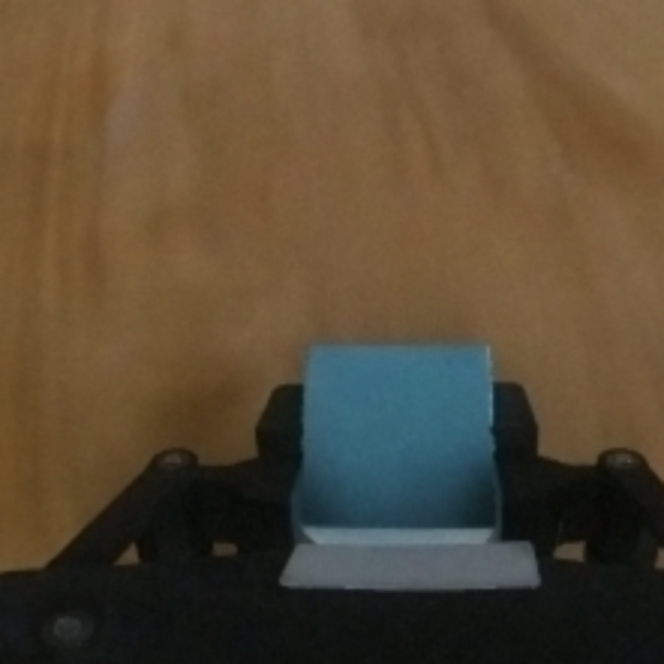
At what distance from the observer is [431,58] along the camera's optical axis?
197mm

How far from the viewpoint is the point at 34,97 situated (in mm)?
206

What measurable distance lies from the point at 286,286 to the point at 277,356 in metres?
0.019

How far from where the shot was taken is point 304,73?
0.198 meters

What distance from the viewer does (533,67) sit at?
193 mm

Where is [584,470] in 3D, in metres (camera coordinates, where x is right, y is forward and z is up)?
(0.037, 0.091, -0.020)

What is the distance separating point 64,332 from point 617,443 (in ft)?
0.458

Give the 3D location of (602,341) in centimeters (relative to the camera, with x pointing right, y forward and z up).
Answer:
(6.5, 15.2, -0.2)

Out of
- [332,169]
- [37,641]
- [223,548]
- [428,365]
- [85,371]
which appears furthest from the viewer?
[332,169]

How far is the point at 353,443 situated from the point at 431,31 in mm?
158

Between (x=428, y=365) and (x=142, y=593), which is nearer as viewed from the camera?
(x=142, y=593)

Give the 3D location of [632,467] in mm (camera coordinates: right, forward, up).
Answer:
(41, 84, -19)

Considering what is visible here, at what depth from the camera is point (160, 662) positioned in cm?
5.3

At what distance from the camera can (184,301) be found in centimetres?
16.6

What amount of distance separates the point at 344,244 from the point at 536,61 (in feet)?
0.306

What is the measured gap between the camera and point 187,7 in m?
0.219

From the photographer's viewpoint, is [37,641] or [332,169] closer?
[37,641]

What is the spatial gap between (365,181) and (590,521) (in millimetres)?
115

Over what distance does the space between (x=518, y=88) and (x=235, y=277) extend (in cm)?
10.4

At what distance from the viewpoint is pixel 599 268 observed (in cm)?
16.0

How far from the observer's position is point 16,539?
0.467 ft

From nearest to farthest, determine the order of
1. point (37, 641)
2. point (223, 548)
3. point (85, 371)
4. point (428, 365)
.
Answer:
point (37, 641)
point (428, 365)
point (223, 548)
point (85, 371)

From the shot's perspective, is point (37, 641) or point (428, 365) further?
point (428, 365)
